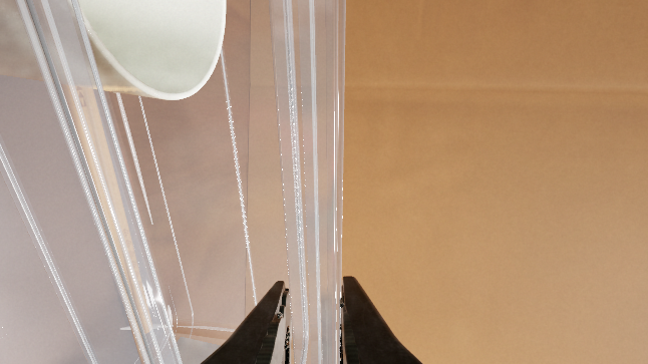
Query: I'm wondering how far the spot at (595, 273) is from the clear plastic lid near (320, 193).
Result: 0.374 metres
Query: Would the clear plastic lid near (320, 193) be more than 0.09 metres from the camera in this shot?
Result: no
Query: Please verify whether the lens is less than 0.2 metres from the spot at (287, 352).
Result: yes
